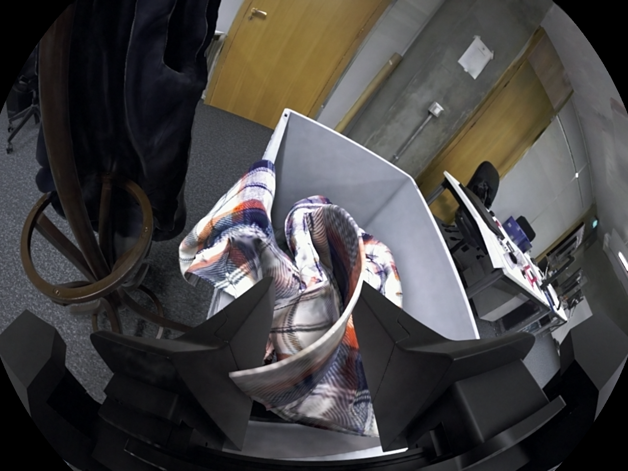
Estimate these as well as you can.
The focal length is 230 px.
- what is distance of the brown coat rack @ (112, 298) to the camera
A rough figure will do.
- Roughly 40 cm.
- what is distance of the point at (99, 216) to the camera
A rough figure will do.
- Roughly 34 cm.
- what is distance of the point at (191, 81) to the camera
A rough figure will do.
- Roughly 27 cm.
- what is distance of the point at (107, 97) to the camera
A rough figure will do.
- Roughly 20 cm.
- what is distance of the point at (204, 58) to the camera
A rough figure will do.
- Roughly 25 cm.
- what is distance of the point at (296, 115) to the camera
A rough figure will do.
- Roughly 48 cm.
